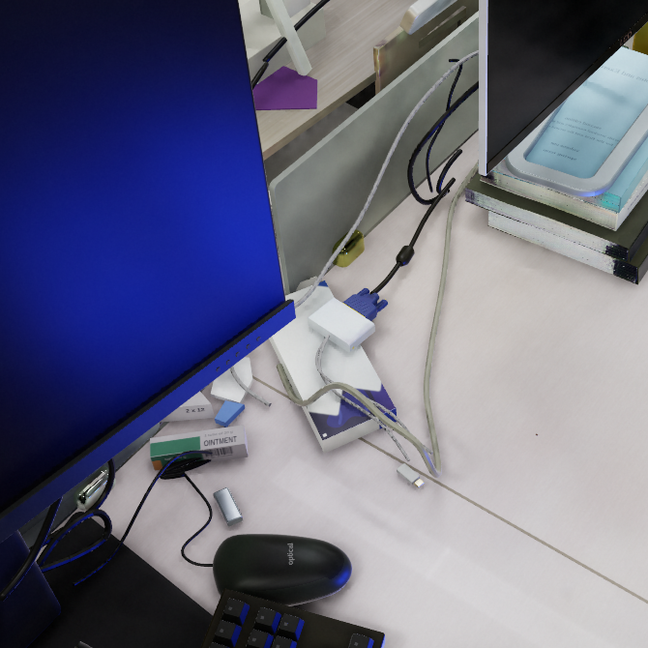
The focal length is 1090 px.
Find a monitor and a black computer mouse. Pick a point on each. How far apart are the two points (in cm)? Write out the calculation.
Monitor: pixel (542, 40), depth ≈ 98.6 cm
Black computer mouse: pixel (251, 562), depth ≈ 90.2 cm
Gap in the image plane ≈ 51.8 cm
Depth gap = 98.6 - 90.2 = 8.4 cm
Total distance = √(gap in the image plane² + depth gap²) = √(51.8² + 8.4²) = 52.5 cm
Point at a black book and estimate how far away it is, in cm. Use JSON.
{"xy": [624, 246], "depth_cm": 113.7}
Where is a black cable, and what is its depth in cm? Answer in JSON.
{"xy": [58, 563], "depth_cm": 87.7}
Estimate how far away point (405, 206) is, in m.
1.241
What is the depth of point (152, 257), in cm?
66.0
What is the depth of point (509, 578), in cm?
93.3
